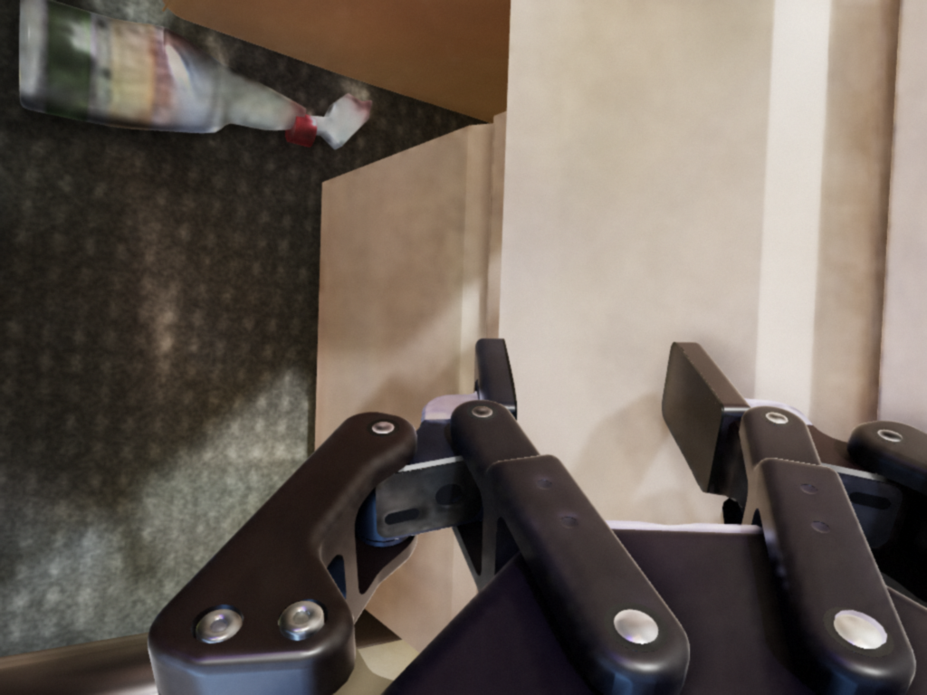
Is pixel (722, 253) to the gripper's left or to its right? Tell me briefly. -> Right, judging by the image.
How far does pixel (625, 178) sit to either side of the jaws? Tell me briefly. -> Approximately 1.7 cm right.
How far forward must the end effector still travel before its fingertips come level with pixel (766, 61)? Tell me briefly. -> Pixel (766, 61): 1.8 cm.
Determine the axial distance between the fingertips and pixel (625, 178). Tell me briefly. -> 4.3 cm more.
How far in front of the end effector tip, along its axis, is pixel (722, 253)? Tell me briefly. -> I'd say 0.8 cm.
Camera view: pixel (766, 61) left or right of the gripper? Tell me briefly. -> Confirmed: right.
